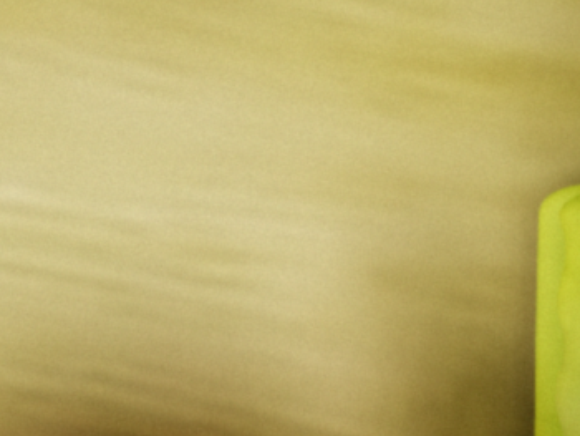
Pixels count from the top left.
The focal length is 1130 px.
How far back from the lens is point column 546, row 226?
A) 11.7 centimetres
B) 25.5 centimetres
B
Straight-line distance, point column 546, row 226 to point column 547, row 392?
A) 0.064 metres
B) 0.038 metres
B
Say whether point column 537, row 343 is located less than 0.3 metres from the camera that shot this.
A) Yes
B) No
A
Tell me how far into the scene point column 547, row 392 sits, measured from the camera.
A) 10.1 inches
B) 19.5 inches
A
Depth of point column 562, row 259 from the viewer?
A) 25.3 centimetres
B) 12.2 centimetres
A
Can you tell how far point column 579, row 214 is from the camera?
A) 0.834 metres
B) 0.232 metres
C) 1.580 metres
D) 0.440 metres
B
